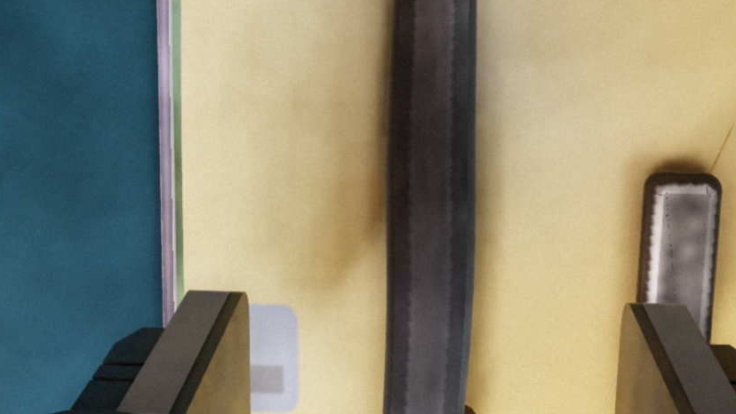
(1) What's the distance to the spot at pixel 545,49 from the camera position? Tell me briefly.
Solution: Close to 6.5 inches.
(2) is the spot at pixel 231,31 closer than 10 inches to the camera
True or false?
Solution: true
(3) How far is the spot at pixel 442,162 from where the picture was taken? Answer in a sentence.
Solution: The camera is 6.2 inches from the spot at pixel 442,162.
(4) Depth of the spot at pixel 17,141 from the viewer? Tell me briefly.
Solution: Around 6.9 inches.
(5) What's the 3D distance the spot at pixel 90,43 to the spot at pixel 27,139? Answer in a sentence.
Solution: It comes to 0.6 inches.
